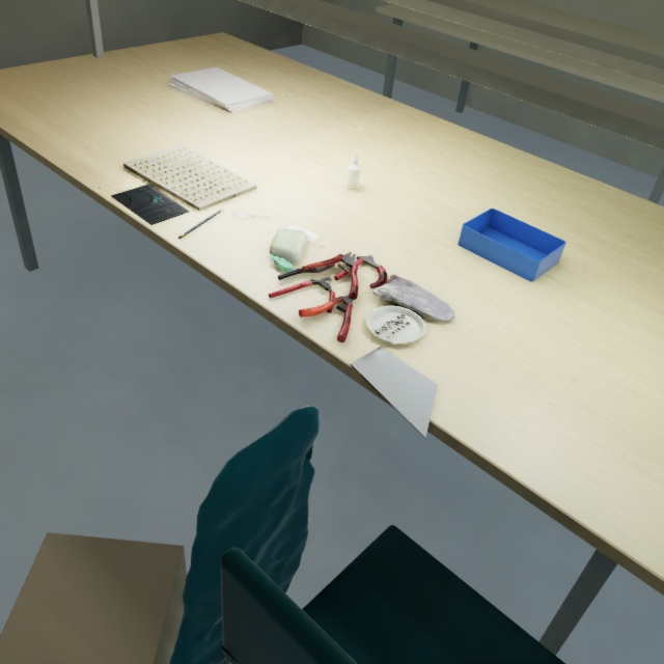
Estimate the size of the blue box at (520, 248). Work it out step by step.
Actual size ≈ 23.3 cm
Edge pixels: (465, 223), (554, 264)
Size in the image = √((554 - 465)² + (264 - 223)²) = 98 px
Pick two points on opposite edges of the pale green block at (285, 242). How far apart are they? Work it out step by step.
Actual size ≈ 7.4 cm
Edge pixels: (273, 237), (303, 249)
Size in the image = √((303 - 273)² + (249 - 237)²) = 32 px
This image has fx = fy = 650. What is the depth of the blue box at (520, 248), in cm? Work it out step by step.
Distance = focal length × actual size / size in the image = 650 × 23.3 / 98 = 154.5 cm
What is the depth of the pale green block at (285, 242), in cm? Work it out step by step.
Distance = focal length × actual size / size in the image = 650 × 7.4 / 32 = 150.3 cm
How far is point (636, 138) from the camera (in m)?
1.028
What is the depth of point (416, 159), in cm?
195.3
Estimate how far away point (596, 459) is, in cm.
107.5
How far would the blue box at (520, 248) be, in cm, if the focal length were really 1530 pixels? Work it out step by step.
Distance = focal length × actual size / size in the image = 1530 × 23.3 / 98 = 363.8 cm
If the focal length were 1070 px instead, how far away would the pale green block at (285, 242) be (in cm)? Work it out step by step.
Distance = focal length × actual size / size in the image = 1070 × 7.4 / 32 = 247.4 cm
